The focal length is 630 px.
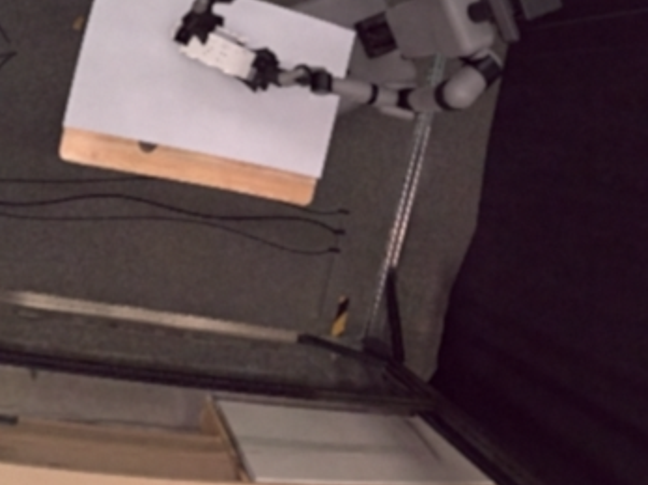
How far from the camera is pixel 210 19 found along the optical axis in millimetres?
1575

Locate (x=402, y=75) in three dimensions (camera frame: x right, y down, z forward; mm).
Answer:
(314, -679, 2467)

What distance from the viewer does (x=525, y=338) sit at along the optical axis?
2.340 meters

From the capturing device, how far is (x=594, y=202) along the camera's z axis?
214.4 cm

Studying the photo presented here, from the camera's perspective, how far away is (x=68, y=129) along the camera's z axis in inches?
67.59

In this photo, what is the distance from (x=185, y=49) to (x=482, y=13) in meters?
0.838

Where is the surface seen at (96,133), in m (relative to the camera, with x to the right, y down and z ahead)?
(-0.666, -0.331, 1.747)

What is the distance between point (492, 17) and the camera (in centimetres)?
144.5

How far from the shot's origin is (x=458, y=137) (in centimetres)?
281.8

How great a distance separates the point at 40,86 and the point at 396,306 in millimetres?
1711

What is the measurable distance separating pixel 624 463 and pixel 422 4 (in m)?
1.487

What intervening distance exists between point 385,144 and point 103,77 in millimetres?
1342

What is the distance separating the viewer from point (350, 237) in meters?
2.721

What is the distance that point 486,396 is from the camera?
2.466m

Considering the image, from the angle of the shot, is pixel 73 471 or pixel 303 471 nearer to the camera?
pixel 73 471

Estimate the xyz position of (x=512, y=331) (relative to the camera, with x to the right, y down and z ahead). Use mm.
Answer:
(759, 347, 2422)

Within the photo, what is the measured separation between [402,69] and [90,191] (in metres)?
1.318

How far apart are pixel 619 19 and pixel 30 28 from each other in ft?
7.242

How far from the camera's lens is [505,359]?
2410 mm
